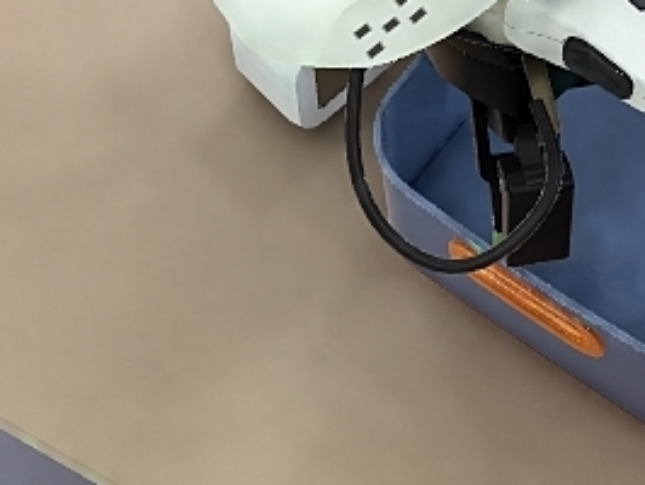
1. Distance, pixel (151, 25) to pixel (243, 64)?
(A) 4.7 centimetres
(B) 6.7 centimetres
B
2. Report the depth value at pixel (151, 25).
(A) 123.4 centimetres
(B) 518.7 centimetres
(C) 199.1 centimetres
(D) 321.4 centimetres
A
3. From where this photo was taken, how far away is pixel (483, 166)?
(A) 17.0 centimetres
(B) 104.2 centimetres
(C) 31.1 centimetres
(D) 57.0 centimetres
B
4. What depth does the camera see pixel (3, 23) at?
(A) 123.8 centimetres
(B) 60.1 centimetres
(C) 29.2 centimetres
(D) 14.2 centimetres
A
